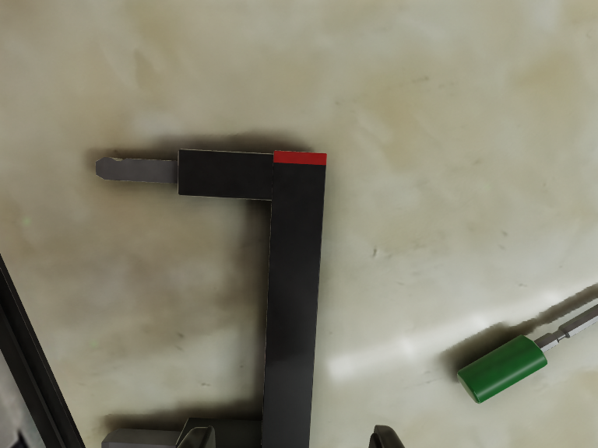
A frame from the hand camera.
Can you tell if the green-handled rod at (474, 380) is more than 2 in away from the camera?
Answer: yes
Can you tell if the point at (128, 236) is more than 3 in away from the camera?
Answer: yes
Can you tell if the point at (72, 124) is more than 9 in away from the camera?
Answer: no
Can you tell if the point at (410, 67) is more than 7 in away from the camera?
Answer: no
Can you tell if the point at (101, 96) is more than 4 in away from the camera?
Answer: yes
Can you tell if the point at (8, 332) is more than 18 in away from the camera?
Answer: no
